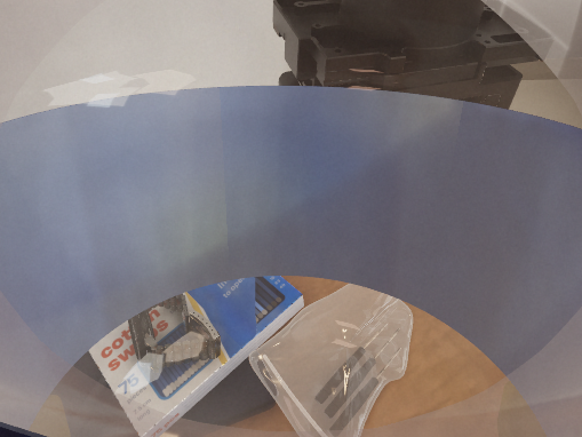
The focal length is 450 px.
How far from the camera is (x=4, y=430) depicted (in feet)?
0.062

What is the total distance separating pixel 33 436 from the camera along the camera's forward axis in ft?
0.061

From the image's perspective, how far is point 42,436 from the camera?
1.8 centimetres

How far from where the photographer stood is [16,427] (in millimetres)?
19

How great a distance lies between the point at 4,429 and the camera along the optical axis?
0.062 feet
